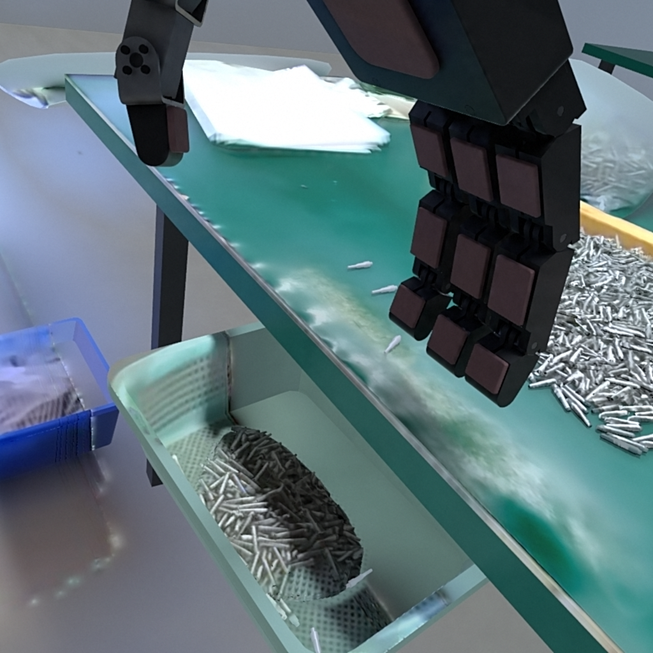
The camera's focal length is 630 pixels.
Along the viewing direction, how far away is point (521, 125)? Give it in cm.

26.9 centimeters

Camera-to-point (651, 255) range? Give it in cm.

66.6 centimeters

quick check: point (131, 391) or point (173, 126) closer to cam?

Point (173, 126)

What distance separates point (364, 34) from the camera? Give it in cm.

25.8 centimeters

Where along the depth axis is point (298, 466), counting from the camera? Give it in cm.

52.9 centimeters

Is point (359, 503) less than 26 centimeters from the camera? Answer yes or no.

No

